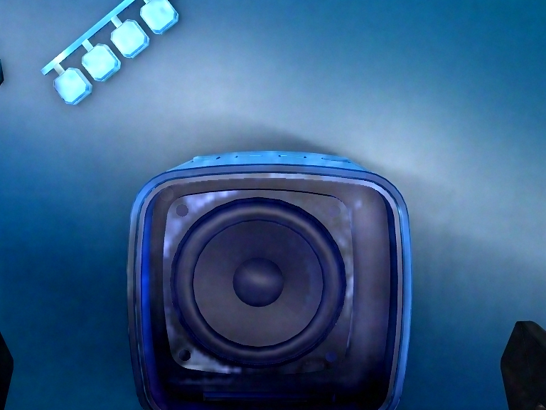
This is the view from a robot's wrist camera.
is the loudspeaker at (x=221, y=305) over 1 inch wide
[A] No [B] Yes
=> B
